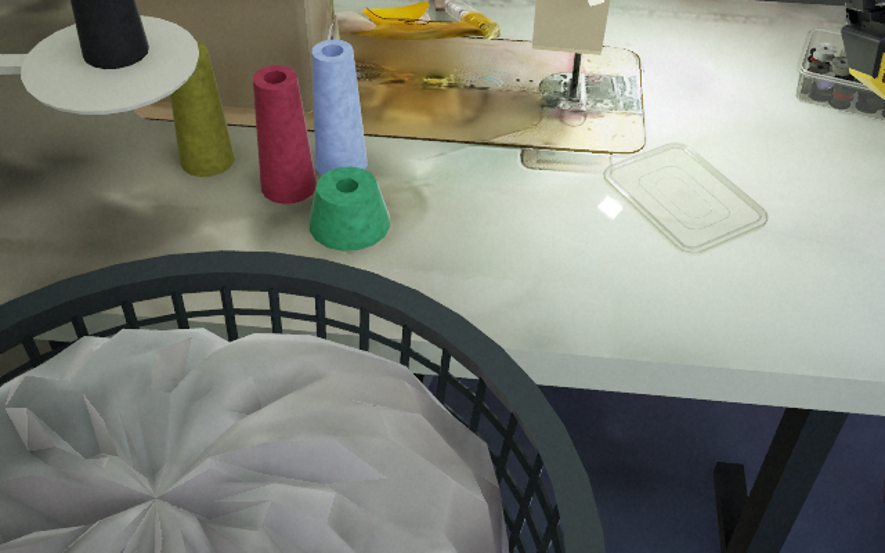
How wide is the green thread cone at pixel (350, 227) from the gripper's point of view? Tell me briefly. -> Maybe 2.4 inches.
How long is it, the crimson thread cone at pixel (280, 122)? Tell me briefly. -> 4.6 inches.
What's the crimson thread cone at pixel (280, 122)'s width? Tell me briefly. -> Approximately 1.6 inches.
I want to know how far the olive green thread cone at pixel (190, 108) is from the black thread cone at pixel (115, 25). Tell me briefly. -> About 7.0 inches apart.
